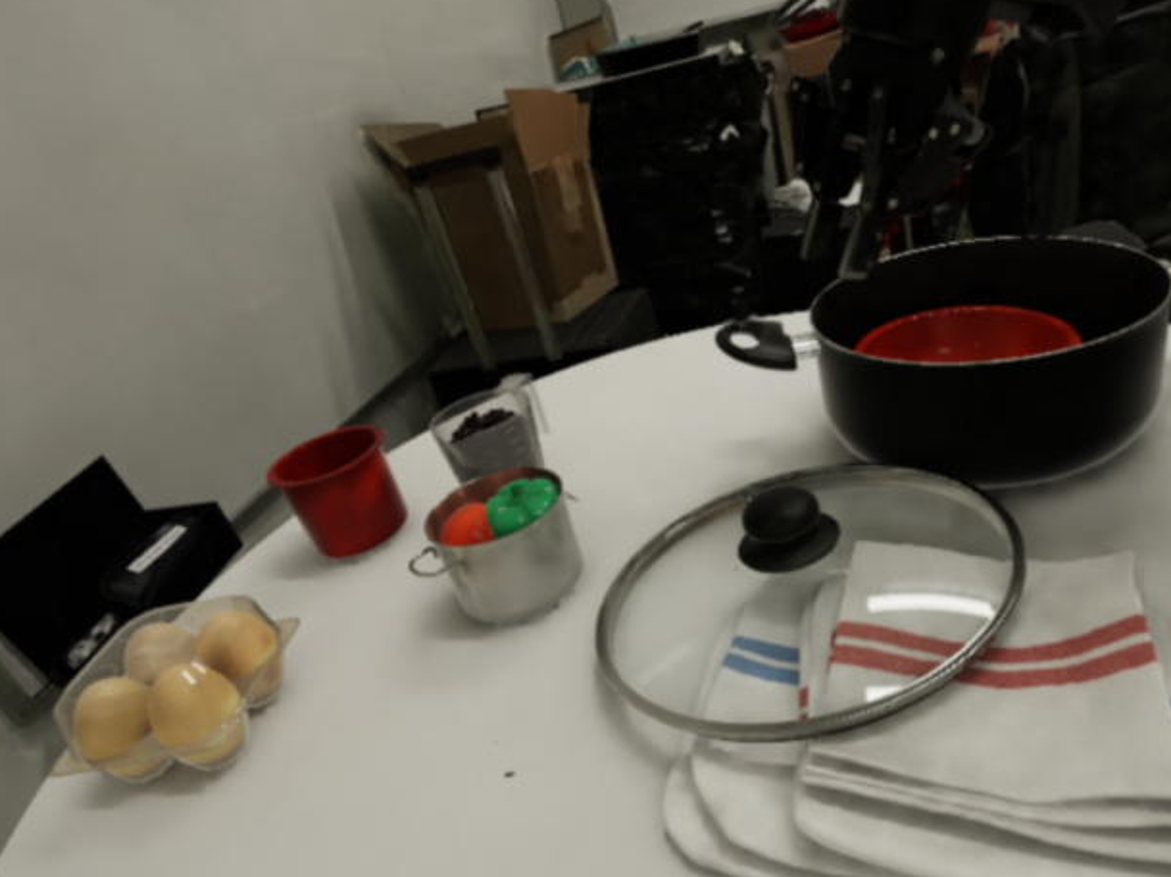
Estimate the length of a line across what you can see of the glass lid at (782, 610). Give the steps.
Actual span ~ 23.6 cm
Opposite edges: (598, 656), (1024, 550)
Span in pixels = sqrt((1024 - 598)**2 + (656 - 550)**2) = 439 px
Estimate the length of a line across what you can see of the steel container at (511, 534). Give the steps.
Actual span ~ 10.6 cm
Opposite edges: (461, 605), (555, 475)
Span in pixels = sqrt((555 - 461)**2 + (605 - 475)**2) = 160 px
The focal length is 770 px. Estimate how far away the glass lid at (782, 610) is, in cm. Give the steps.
Depth = focal length * actual span / span in pixels = 770 * 23.6 / 439 = 41.4 cm
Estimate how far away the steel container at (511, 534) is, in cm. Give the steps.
Depth = focal length * actual span / span in pixels = 770 * 10.6 / 160 = 51.0 cm
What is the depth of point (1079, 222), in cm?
168.5
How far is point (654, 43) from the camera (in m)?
1.722
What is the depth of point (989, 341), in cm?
64.2
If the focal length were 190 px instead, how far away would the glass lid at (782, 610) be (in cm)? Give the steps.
Depth = focal length * actual span / span in pixels = 190 * 23.6 / 439 = 10.2 cm
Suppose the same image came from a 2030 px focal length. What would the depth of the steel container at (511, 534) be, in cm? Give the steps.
Depth = focal length * actual span / span in pixels = 2030 * 10.6 / 160 = 134.5 cm
